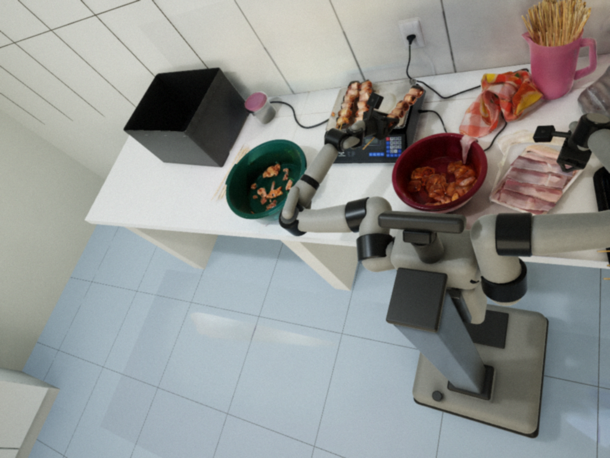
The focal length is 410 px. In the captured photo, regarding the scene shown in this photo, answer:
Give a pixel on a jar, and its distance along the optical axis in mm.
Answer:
(265, 113), 1888 mm

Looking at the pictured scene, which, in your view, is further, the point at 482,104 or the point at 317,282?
the point at 317,282

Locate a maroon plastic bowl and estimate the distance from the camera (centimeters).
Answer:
[436,155], 141.6 centimeters

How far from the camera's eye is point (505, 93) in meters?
1.33

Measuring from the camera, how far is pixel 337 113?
161.3cm

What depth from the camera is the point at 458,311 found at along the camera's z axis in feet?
3.58

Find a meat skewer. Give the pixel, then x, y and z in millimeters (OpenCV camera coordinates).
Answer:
(395, 113), at (308, -390, 1403)

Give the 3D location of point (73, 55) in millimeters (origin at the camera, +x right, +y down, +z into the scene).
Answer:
(-1227, -918, 2196)

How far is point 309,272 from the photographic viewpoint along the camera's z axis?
2.51 metres

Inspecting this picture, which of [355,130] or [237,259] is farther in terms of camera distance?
[237,259]

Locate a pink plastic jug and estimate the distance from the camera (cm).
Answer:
(548, 78), 127.0 cm

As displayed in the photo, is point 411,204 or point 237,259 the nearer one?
point 411,204

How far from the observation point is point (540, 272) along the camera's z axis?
1946mm

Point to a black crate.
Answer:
(192, 99)

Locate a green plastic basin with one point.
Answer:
[244, 208]

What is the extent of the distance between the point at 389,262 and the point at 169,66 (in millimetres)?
1604

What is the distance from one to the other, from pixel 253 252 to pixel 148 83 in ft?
3.94

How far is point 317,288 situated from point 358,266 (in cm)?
28.1

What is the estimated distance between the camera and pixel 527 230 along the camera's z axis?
0.78m

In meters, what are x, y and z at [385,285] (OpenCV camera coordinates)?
(0.437, 0.310, 2.259)

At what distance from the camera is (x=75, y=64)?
7.432 feet

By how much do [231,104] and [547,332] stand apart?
169.9 centimetres

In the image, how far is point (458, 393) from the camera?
1653 millimetres
